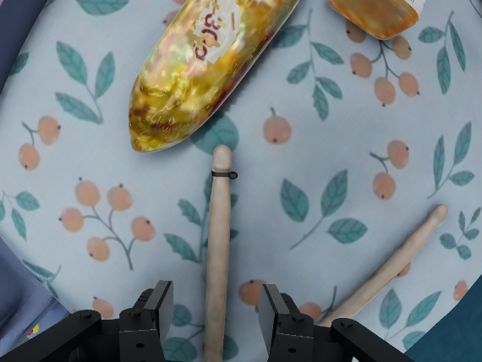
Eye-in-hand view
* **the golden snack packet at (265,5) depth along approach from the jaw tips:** 2.6 cm
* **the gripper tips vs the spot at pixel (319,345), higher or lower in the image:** higher
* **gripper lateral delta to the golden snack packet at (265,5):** right: 3.0 cm
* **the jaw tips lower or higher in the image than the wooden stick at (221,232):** lower
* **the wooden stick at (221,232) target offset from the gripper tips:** right: 0.3 cm, up: 2.4 cm, forward: 6.4 cm
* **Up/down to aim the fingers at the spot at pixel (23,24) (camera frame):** up
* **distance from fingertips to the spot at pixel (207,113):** 11.0 cm
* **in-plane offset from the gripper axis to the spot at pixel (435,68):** right: 18.9 cm, up: 16.4 cm
